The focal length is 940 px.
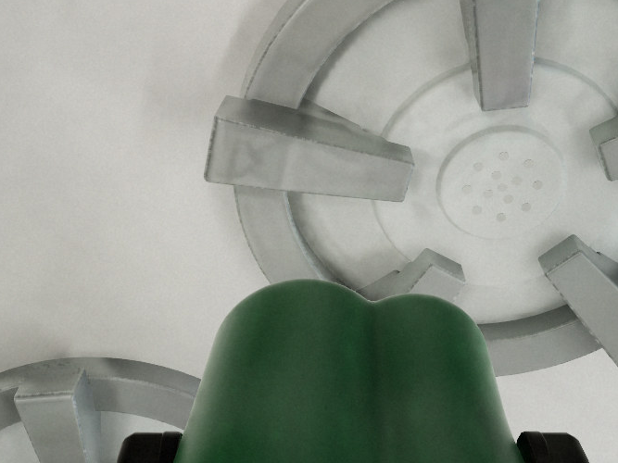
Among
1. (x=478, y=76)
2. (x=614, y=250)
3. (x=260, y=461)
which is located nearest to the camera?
(x=260, y=461)

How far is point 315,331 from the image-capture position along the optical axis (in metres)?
0.112

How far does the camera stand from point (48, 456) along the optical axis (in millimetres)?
264

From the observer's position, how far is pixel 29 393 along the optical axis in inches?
10.02

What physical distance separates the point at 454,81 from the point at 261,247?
66 mm

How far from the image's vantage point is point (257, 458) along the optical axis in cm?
9.1

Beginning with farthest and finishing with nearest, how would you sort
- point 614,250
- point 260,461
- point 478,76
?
point 614,250, point 478,76, point 260,461

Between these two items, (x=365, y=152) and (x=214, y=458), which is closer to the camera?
(x=214, y=458)

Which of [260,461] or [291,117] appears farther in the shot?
[291,117]

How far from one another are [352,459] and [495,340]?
0.563 ft

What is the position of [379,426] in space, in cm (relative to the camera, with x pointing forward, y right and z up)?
(10.3, 0.8, -2.1)

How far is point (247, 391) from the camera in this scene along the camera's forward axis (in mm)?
103

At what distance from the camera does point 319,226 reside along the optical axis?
0.807 feet

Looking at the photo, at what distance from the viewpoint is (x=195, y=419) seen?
0.104 meters

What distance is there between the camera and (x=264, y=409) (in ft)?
0.323

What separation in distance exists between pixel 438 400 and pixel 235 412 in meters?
0.023

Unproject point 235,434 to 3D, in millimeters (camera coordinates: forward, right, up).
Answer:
(95, -7, -21)

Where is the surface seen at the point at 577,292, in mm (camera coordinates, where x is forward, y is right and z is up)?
(234, 67, -15)

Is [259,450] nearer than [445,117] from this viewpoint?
Yes

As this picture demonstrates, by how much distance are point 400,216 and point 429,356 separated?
121 millimetres

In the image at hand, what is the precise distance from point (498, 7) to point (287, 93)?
53 millimetres

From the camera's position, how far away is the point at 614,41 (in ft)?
0.710

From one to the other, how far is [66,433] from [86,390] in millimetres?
13
